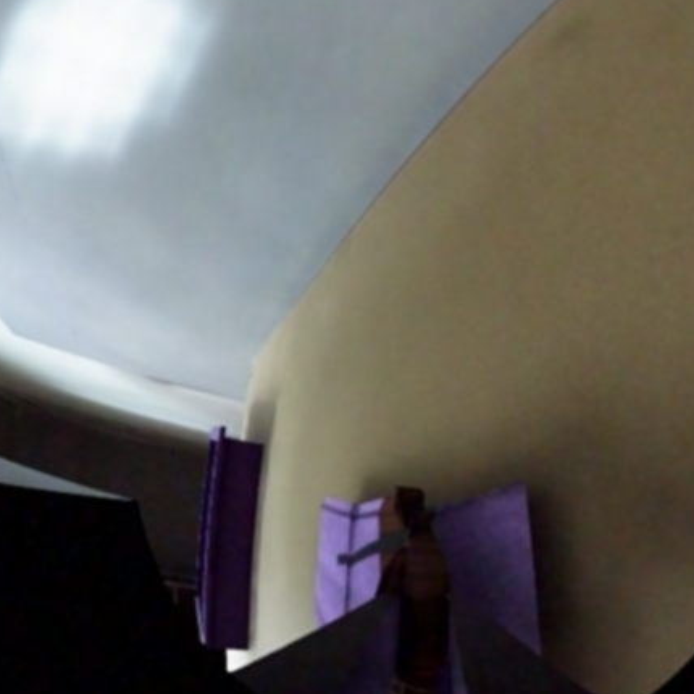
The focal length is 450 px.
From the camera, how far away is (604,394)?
11.4 cm

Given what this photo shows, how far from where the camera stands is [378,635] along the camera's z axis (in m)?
0.083

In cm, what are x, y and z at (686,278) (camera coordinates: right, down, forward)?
(9.0, -1.8, 9.3)

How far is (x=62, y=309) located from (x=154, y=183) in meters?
0.572

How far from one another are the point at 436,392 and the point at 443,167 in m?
0.148

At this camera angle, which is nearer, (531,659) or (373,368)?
(531,659)

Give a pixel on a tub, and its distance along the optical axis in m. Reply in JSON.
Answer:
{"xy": [226, 538], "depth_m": 0.580}

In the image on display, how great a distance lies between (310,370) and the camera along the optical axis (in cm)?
45.3

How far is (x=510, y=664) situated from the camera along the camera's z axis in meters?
0.061

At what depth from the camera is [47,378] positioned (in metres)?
1.598

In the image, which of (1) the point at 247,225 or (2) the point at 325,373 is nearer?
(2) the point at 325,373

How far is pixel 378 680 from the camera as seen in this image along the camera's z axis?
0.080m

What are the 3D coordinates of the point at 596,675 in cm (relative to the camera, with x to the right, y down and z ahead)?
(6.3, 9.7, 8.9)

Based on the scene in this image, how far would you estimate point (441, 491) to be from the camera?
0.186 m

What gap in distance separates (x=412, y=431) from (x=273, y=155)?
294 millimetres

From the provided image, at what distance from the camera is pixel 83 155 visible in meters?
0.405

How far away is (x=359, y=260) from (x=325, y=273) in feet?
0.389

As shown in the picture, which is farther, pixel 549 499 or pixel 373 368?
pixel 373 368
